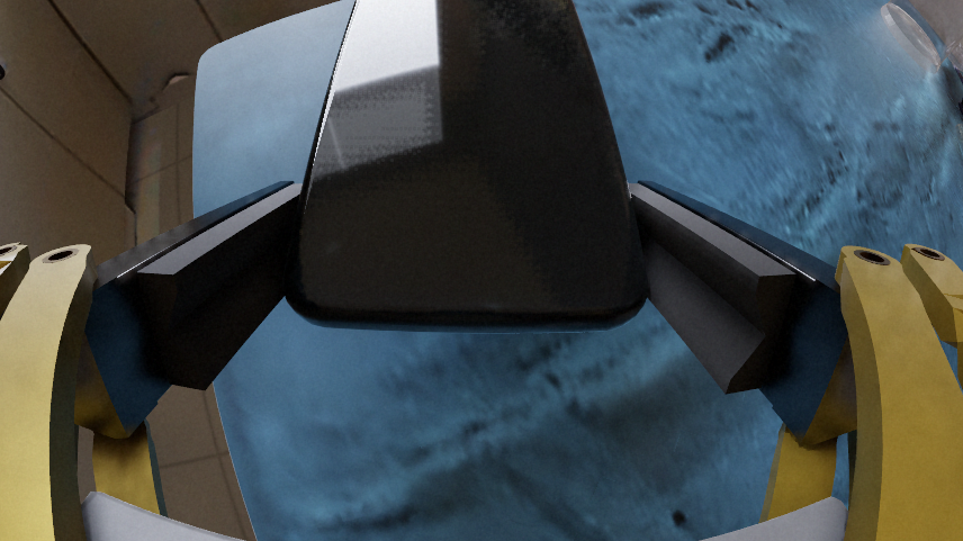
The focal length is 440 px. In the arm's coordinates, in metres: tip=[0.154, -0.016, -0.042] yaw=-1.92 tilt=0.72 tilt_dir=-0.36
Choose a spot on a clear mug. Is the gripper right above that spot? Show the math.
Clear mug: pixel (899, 25)
Going straight down, the gripper lands at: (465, 236)
Offset right in the image ≈ 0.394 m
Offset up in the image ≈ 0.197 m
Image right, in the arm's axes = (cos(yaw), sin(yaw)) = (cos(-1.92), sin(-1.92)) = (-0.342, -0.940)
Image up, in the arm's axes = (-sin(yaw), cos(yaw)) = (0.940, -0.342)
Move = offset right * image right + offset up * image up = 0.394 * (-0.342, -0.940) + 0.197 * (0.940, -0.342) = (0.050, -0.438) m
Target = tip + move = (0.154, -0.016) + (0.050, -0.438) = (0.204, -0.454) m
Length of the move = sqrt(0.050^2 + (-0.438)^2) = 0.441 m
Lined up (within 0.02 m)? 0.441 >= 0.02, so no
